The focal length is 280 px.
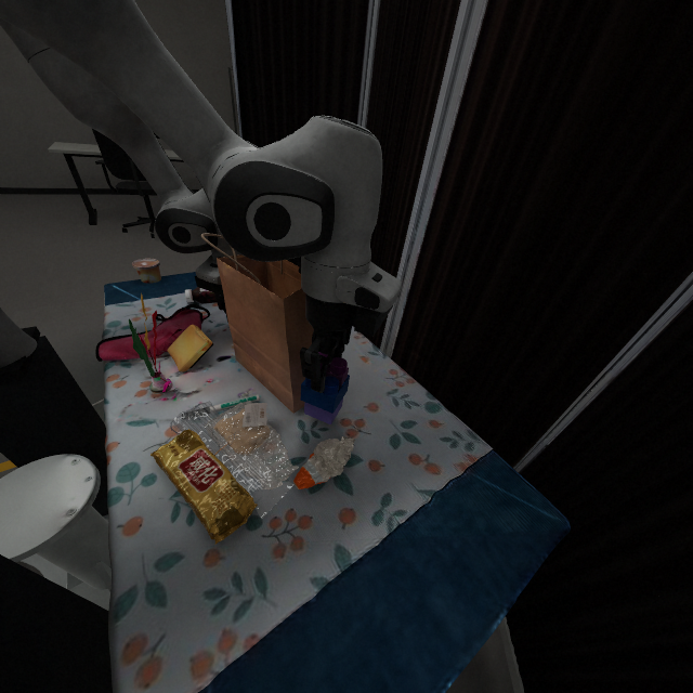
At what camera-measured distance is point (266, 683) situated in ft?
0.967

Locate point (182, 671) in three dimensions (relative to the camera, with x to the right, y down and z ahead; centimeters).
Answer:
(-17.3, 34.3, 29.3)

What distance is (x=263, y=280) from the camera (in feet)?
2.067

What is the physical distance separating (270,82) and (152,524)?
1388mm

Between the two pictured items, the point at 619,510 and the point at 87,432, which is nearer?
the point at 619,510

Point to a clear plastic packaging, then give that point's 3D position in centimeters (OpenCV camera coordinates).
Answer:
(197, 421), at (-26.5, 13.4, 49.5)

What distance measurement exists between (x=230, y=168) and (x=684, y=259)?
0.734 m

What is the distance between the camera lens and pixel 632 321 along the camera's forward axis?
56.4cm

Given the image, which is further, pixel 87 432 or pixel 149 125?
pixel 87 432

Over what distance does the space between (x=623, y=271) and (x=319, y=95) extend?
1089 millimetres

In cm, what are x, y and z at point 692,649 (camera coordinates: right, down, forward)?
(51.8, 45.3, 41.7)

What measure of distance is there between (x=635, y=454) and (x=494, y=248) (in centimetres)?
49.8

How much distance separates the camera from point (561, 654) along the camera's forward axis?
0.620 metres

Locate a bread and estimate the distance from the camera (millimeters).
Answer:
(243, 428), 473 millimeters

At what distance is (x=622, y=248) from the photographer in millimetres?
528

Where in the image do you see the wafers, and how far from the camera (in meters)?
(223, 506), 0.383 meters

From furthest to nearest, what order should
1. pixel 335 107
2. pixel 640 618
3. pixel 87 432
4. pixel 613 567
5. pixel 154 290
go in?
pixel 335 107, pixel 154 290, pixel 87 432, pixel 613 567, pixel 640 618

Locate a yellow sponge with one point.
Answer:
[193,352]

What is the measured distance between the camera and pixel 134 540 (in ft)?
1.237

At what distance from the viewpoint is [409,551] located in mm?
404

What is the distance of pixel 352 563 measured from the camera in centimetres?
38.3

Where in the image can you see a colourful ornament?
(160, 387)
